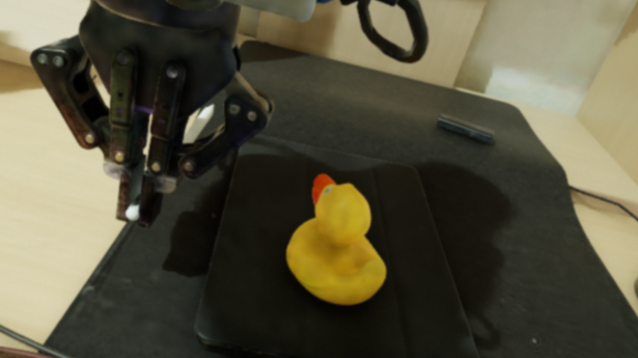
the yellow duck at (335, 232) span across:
5.9 centimetres
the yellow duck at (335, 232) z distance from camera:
31.7 centimetres
